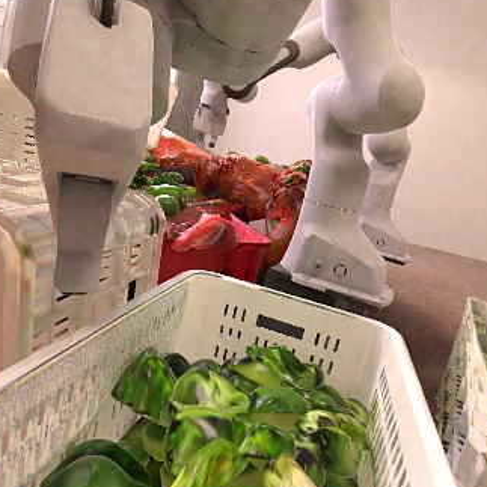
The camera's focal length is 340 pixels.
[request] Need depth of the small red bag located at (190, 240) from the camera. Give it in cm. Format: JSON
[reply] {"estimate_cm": 74}
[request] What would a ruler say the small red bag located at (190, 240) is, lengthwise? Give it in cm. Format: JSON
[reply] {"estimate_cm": 16}
